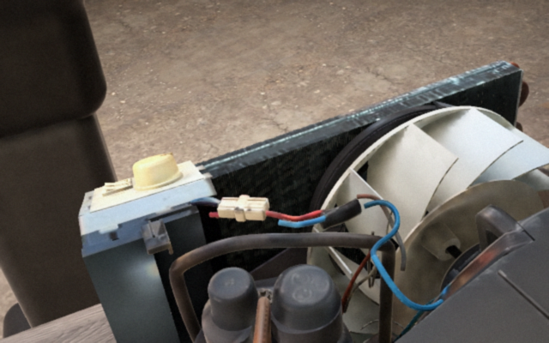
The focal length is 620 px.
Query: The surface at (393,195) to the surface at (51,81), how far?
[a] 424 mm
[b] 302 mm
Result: a
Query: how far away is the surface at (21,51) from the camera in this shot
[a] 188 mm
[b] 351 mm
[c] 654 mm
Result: c
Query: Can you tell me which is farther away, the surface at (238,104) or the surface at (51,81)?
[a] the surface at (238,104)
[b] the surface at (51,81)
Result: a
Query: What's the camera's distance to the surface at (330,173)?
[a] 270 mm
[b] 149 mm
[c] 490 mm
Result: c
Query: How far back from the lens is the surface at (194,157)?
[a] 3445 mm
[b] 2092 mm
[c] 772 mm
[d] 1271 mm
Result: b
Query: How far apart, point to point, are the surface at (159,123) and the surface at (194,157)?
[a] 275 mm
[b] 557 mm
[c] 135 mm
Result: a
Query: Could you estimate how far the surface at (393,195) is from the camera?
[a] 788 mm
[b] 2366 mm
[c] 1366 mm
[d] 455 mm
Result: d
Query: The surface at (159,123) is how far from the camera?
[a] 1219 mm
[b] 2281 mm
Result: b
